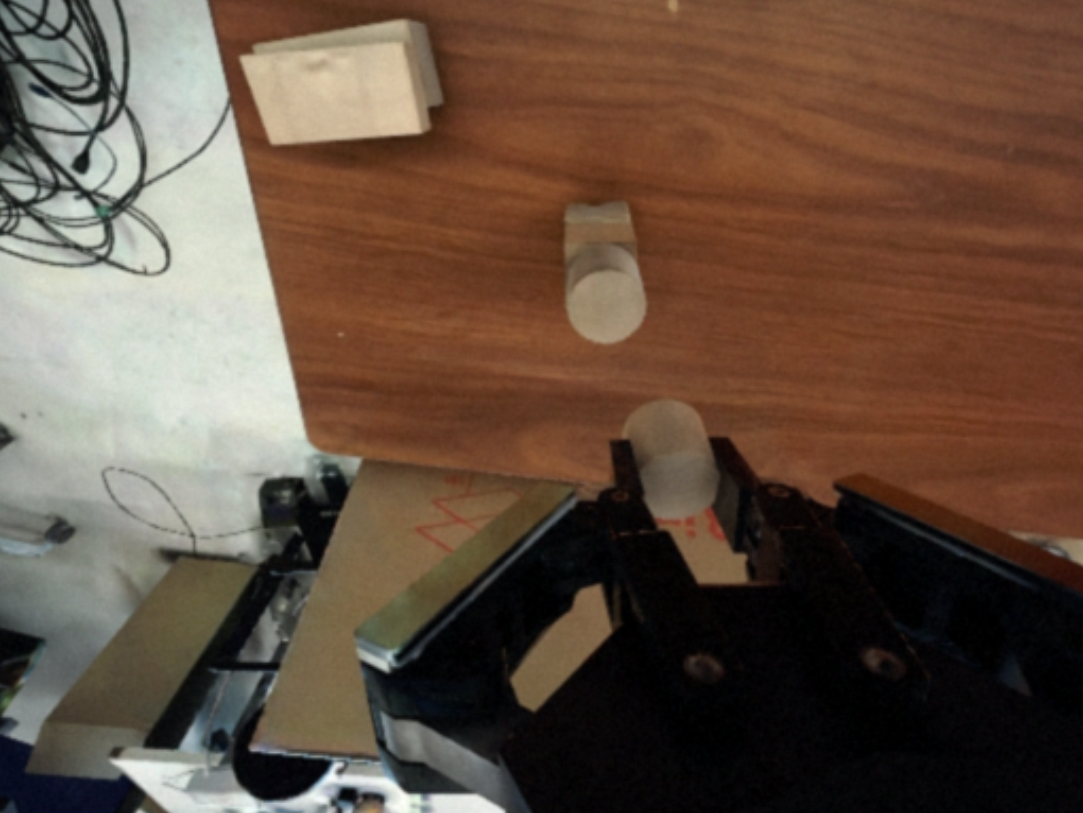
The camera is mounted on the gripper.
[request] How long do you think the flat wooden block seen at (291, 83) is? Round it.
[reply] roughly 6 cm
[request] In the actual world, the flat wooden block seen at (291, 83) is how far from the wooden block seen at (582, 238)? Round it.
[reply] roughly 12 cm
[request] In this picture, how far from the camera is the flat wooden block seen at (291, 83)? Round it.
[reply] roughly 18 cm
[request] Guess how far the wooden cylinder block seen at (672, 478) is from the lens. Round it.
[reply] roughly 15 cm
